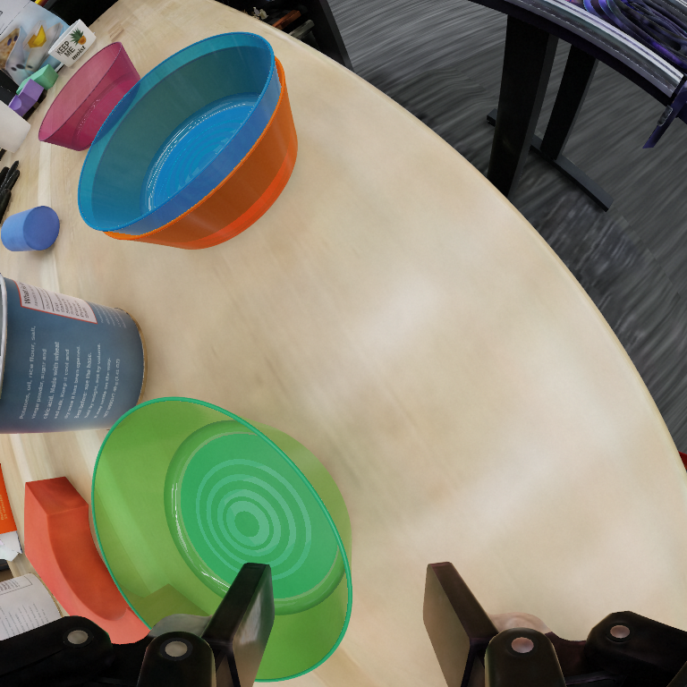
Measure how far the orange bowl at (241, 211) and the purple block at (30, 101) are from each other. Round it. 64 centimetres
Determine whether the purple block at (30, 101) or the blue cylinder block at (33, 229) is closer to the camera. The blue cylinder block
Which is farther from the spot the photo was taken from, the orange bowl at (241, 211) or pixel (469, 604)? The orange bowl at (241, 211)
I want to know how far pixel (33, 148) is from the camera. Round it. 30 centimetres
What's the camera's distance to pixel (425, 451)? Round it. 13 centimetres
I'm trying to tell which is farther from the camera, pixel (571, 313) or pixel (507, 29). Pixel (507, 29)
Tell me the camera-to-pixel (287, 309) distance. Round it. 15 centimetres
